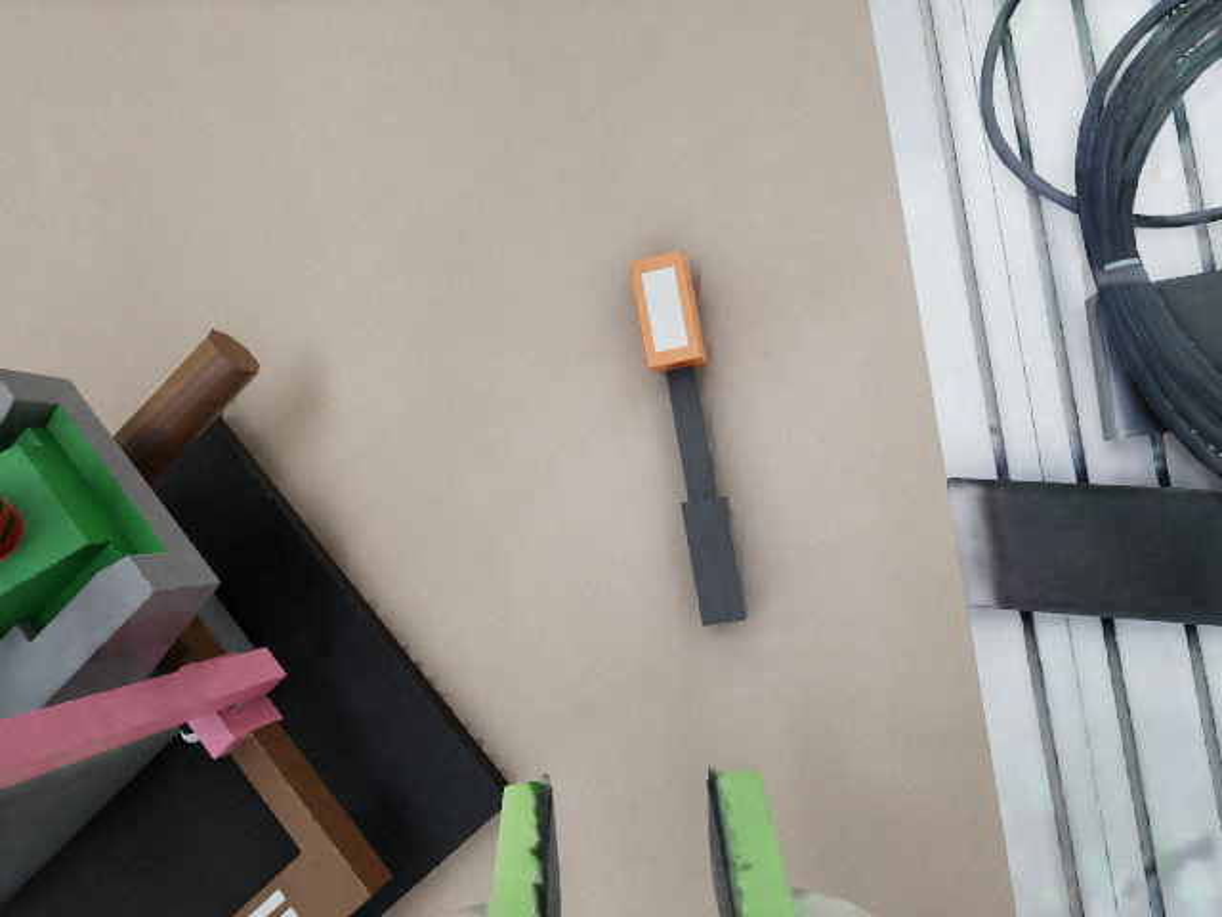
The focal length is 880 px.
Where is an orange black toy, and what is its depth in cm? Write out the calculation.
Pixel: (718, 579)
Edges: (657, 256), (724, 622)
Apparent size = √((724 − 657)² + (622 − 256)²) = 372 px
Physical size ≈ 10.1 cm
Distance = focal length × physical size / apparent size = 880 × 10.1 / 372 = 23.9 cm
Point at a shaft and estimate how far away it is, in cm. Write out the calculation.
Pixel: (172, 413)
Edges: (160, 382), (207, 426)
Apparent size = √((207 − 160)² + (426 − 382)²) = 64 px
Physical size ≈ 1.7 cm
Distance = focal length × physical size / apparent size = 880 × 1.7 / 64 = 23.4 cm
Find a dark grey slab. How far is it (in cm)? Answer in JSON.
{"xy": [1131, 411], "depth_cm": 34.6}
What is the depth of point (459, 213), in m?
0.274
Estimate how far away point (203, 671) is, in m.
0.216
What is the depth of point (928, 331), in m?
0.383
